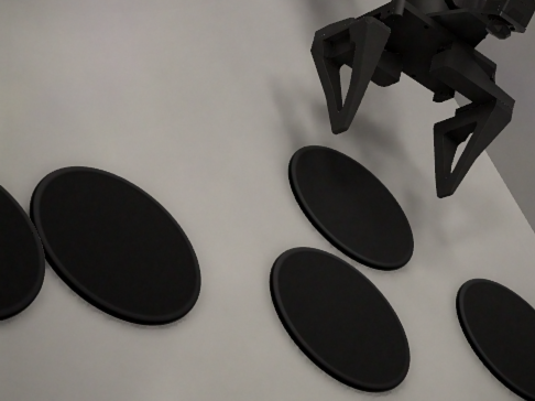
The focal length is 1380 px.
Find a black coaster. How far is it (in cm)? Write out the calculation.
Pixel: (374, 339)
Endpoints: (277, 257), (401, 382)
Apparent span = sqrt((401 - 277)^2 + (382 - 257)^2) = 176 px
True span: about 11.2 cm
Depth = focal length * true span / apparent span = 1380 * 11.2 / 176 = 87.8 cm
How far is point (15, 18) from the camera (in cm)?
87.8
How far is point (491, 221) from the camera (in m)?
1.124
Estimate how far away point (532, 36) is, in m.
1.284
